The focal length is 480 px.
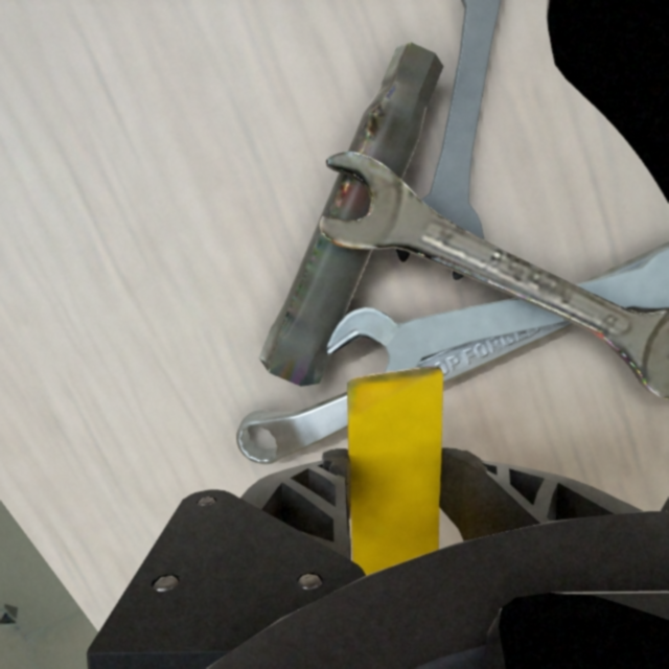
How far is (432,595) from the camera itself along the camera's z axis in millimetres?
21

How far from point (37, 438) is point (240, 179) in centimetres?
14.5

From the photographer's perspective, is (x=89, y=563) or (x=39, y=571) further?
(x=39, y=571)

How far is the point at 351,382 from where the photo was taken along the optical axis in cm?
11.2

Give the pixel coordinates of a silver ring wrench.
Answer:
(299, 430)

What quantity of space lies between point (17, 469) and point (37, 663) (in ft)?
4.419

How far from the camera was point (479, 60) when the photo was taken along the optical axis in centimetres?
16.3

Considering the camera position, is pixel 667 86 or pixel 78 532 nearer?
pixel 667 86

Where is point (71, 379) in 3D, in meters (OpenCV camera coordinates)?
(-0.112, 0.019, 0.203)

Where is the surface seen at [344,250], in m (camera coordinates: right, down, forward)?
(0.003, -0.029, 0.163)

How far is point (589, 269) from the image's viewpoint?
0.595ft

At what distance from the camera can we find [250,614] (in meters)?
0.045

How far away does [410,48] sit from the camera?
0.497ft

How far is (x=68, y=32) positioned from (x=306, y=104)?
90 millimetres

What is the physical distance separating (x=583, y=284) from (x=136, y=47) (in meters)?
0.182

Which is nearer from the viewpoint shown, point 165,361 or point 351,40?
point 351,40

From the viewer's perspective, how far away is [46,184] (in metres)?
0.185

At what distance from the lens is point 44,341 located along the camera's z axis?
200mm

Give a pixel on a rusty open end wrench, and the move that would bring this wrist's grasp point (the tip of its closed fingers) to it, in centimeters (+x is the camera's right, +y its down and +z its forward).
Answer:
[441,239], offset (2.0, -7.0, 2.6)
